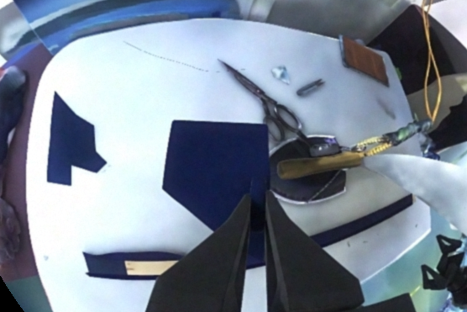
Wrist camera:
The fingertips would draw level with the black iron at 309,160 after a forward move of 0.204 m.
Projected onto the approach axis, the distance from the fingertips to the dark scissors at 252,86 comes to 0.396 m.
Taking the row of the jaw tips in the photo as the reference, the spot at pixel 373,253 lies below it.
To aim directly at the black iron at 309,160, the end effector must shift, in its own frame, down.
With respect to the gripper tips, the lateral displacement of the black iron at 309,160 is 0.085 m right.
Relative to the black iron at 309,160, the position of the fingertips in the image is lower.
